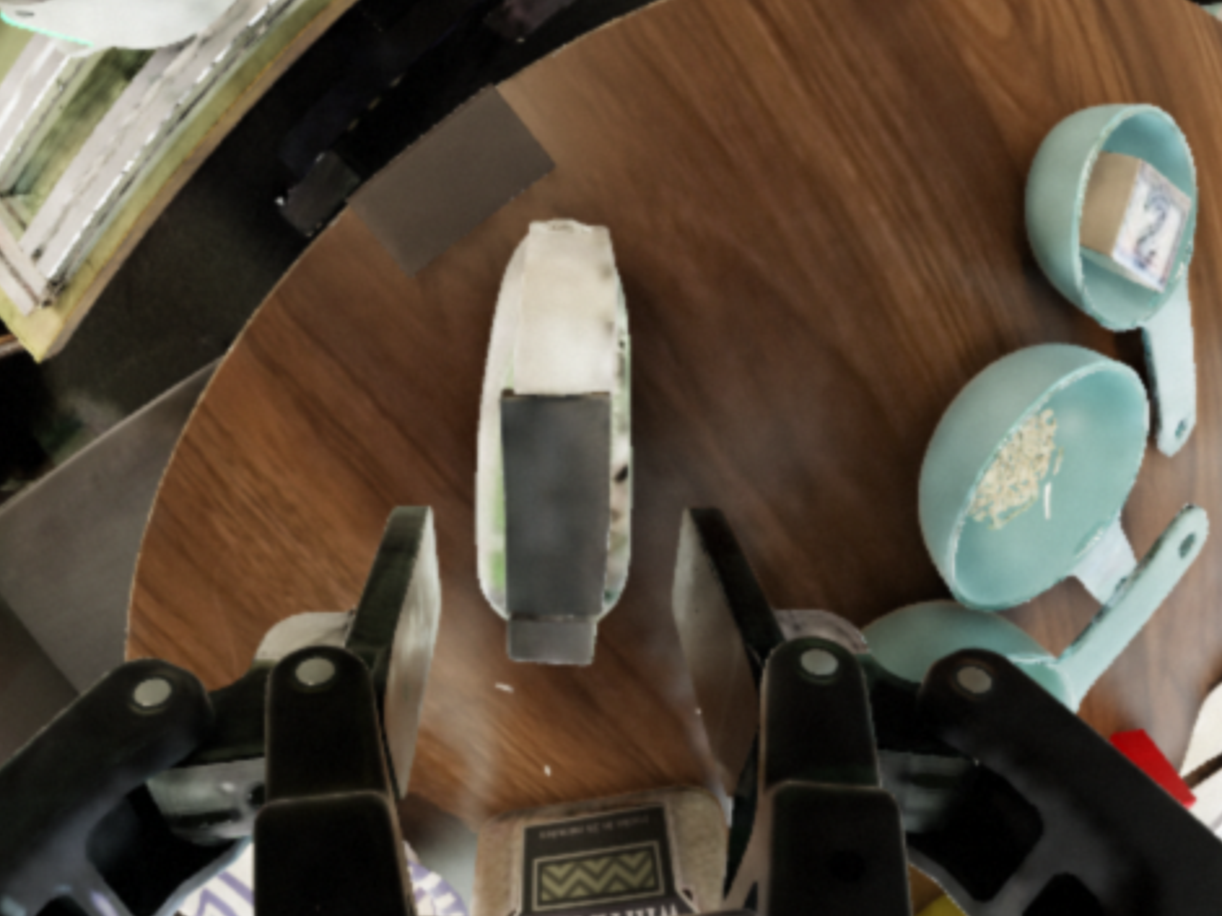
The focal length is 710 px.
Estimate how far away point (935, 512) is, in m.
0.162
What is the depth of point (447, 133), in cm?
16.5
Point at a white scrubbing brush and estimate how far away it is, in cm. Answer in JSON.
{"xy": [577, 450], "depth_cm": 12.9}
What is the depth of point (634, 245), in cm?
17.7
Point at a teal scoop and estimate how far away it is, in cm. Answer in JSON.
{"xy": [1023, 445], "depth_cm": 18.6}
